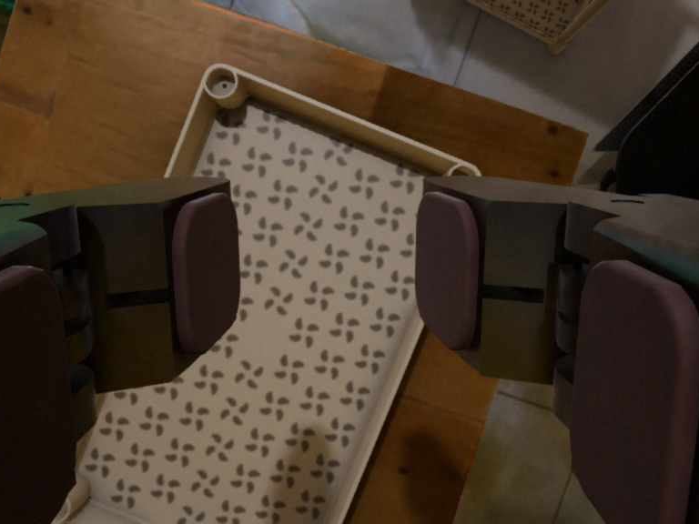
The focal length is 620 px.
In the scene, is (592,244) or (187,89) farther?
(187,89)

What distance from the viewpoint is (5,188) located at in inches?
17.69

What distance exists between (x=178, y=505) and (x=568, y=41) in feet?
3.007

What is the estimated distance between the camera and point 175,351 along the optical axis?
11.3 centimetres

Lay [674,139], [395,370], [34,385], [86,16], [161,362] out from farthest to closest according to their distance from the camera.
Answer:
[674,139], [86,16], [395,370], [161,362], [34,385]

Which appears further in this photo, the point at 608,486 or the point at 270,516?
the point at 270,516

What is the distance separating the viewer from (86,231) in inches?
4.00

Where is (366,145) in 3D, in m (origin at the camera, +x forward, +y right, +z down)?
(0.426, 0.012, -0.081)

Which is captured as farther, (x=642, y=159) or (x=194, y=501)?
(x=642, y=159)

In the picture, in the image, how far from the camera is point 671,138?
81.4cm

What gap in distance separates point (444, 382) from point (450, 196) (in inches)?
13.73

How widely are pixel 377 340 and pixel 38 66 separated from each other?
313 mm

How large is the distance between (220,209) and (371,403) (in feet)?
1.075

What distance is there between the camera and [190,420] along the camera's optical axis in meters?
0.435

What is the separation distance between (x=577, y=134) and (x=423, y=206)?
1.152 feet

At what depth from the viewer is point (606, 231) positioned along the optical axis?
0.245ft

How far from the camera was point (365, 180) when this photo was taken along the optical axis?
1.401 feet

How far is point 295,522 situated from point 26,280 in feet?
1.359

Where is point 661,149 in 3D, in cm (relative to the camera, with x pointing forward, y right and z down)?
(81.4, 41.3, -14.9)

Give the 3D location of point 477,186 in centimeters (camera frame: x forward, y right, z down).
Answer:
(12.8, 2.7, -1.6)

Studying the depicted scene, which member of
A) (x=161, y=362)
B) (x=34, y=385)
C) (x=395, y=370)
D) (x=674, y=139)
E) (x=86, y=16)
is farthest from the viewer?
(x=674, y=139)

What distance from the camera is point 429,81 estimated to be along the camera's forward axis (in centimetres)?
44.4

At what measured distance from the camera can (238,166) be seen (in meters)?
0.428
